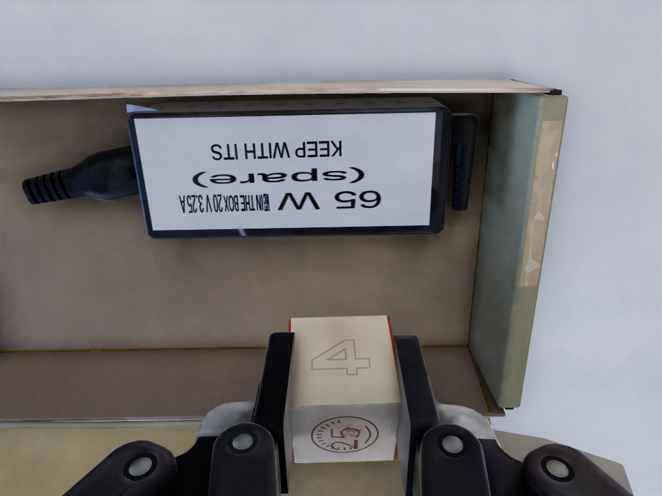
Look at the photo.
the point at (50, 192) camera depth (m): 0.188
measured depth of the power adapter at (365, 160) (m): 0.171
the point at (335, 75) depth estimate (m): 0.190
